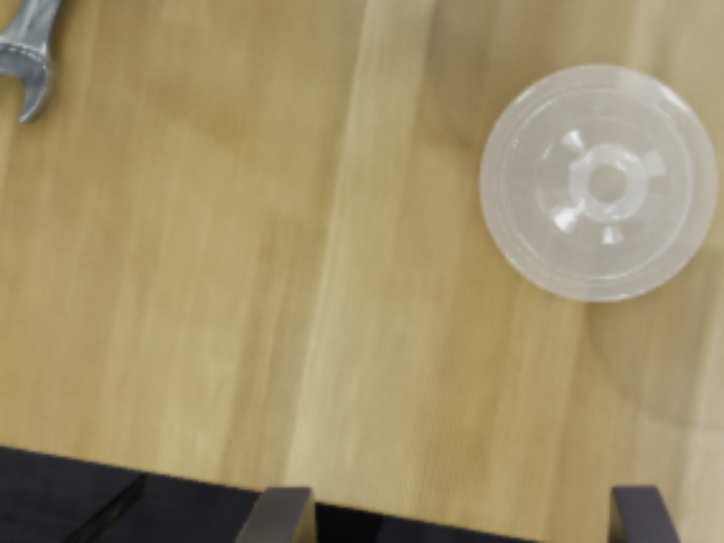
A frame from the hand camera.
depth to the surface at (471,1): 25 cm
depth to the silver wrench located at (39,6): 27 cm
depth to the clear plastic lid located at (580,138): 22 cm
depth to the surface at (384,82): 26 cm
